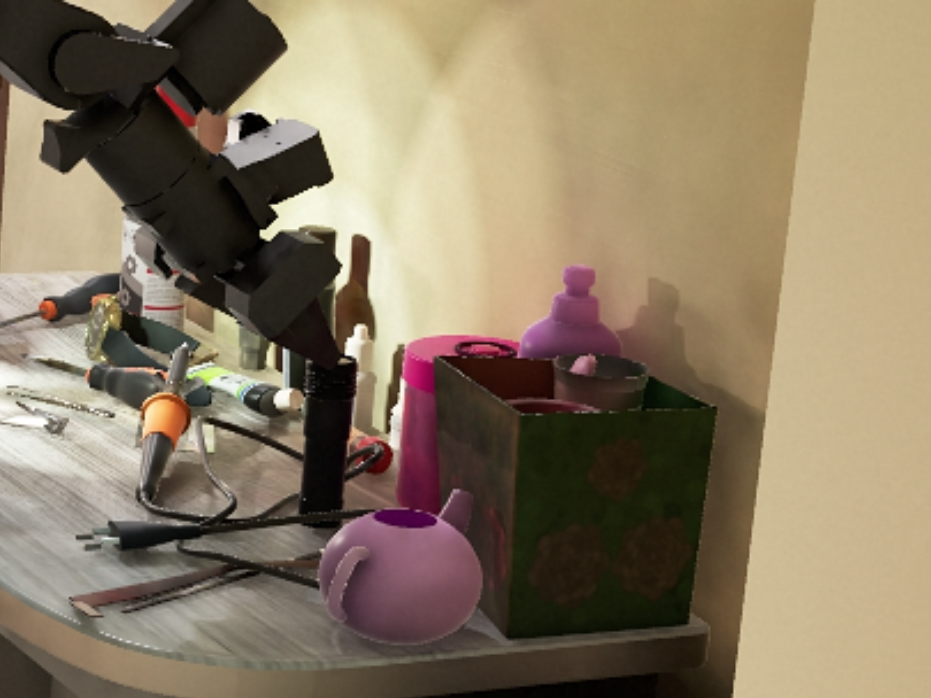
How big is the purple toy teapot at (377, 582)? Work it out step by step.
True size ≈ 8.8 cm
Edge pixels: (322, 598), (477, 556)
Size in pixels = √((477 − 322)² + (598 − 556)²) = 161 px
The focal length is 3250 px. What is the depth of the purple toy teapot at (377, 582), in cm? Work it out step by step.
Distance = focal length × true size / size in pixels = 3250 × 8.8 / 161 = 177.6 cm
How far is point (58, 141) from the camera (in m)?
1.849
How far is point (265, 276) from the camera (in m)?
1.841
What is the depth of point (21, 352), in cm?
234.9
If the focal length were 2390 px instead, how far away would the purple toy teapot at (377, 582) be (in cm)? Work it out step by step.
Distance = focal length × true size / size in pixels = 2390 × 8.8 / 161 = 130.6 cm
